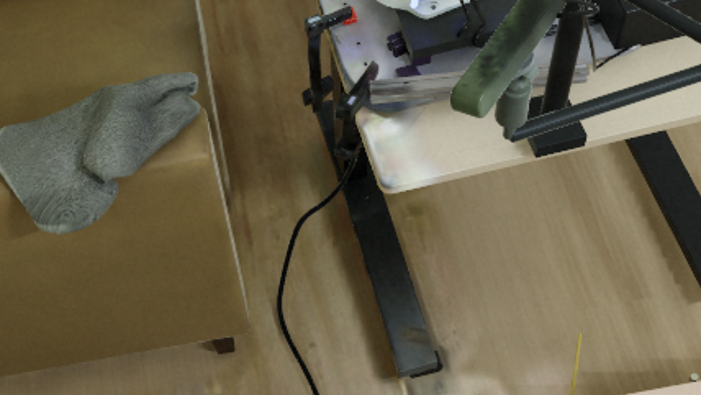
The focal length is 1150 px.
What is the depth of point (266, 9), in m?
2.788
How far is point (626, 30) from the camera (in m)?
1.615
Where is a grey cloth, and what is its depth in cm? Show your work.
Position in the image: (143, 117)
Opposite edges: (12, 190), (194, 117)
Span in the image = √((194 − 12)² + (190 − 117)²) = 196 px
True span ≈ 28.9 cm
Distance from the camera = focal length × true span ÷ span in the image = 1150 × 28.9 ÷ 196 = 169.6 cm
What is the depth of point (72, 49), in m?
2.130
